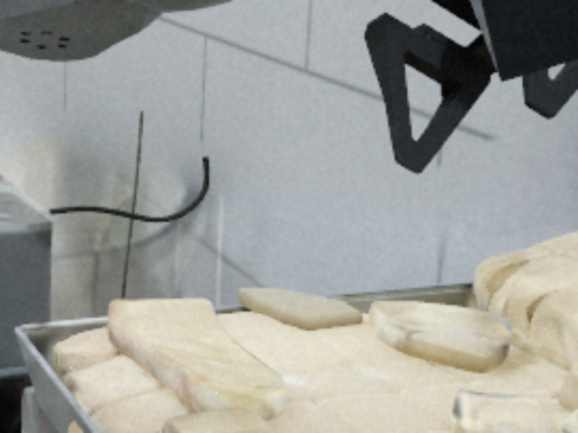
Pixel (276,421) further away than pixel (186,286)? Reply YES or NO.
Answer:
NO
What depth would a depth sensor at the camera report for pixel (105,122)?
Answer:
about 2.29m
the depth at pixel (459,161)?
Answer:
about 1.41m
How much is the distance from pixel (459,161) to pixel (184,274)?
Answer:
about 0.72m
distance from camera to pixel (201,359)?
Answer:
about 0.68m
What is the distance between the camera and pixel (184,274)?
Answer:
about 2.04m
